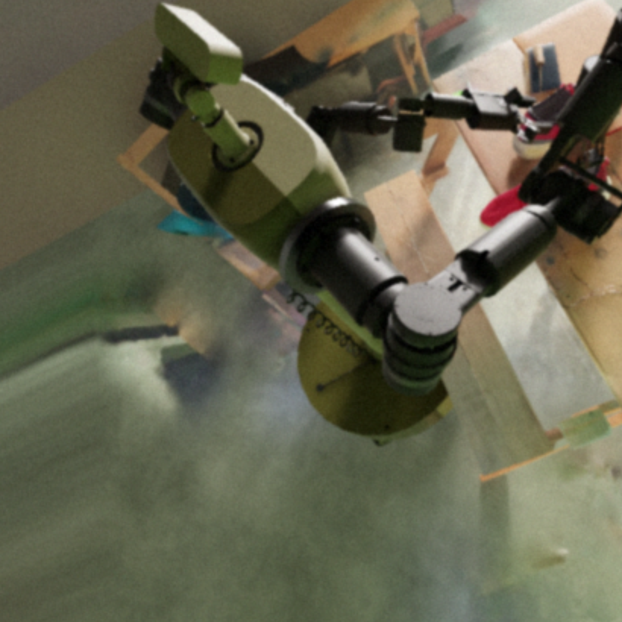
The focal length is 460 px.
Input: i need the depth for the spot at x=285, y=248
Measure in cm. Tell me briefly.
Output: Somewhere near 65.2 cm.
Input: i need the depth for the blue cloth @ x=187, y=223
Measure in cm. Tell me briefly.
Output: Somewhere near 163.7 cm.
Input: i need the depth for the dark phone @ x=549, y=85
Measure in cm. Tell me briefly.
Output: Somewhere near 114.7 cm.
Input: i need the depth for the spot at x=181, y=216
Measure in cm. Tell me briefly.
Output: Somewhere near 161.2 cm.
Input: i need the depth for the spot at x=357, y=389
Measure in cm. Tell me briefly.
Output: Somewhere near 148.3 cm.
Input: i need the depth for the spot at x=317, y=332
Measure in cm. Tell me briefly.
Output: Somewhere near 161.5 cm.
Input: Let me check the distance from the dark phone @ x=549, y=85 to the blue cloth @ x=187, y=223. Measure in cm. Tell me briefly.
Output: ~117.9 cm
